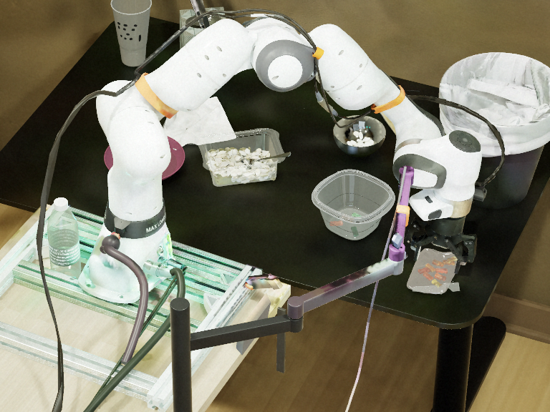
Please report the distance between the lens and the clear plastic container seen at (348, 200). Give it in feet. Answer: 14.6 ft
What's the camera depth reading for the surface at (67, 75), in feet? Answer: 15.9 ft
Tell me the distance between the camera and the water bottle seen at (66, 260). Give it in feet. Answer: 13.6 ft
